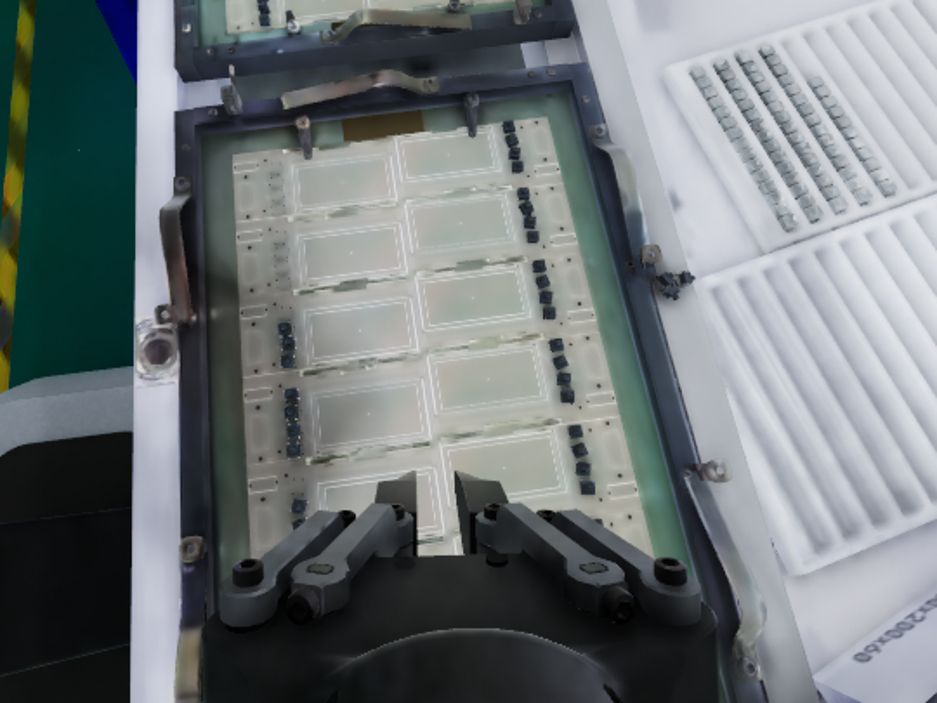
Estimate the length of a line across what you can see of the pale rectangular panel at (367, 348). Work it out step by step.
True span ≈ 18.7 cm
Endpoints: (241, 354), (599, 337)
Span in the image = √((599 - 241)² + (354 - 337)²) = 358 px
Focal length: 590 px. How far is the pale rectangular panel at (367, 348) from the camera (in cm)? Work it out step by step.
Distance from the camera = focal length × true span / span in the image = 590 × 18.7 / 358 = 30.8 cm
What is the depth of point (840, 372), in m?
0.349
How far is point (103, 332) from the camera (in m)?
1.067
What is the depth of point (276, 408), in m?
0.300
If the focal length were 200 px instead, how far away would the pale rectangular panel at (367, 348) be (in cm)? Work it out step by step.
Distance from the camera = focal length × true span / span in the image = 200 × 18.7 / 358 = 10.4 cm
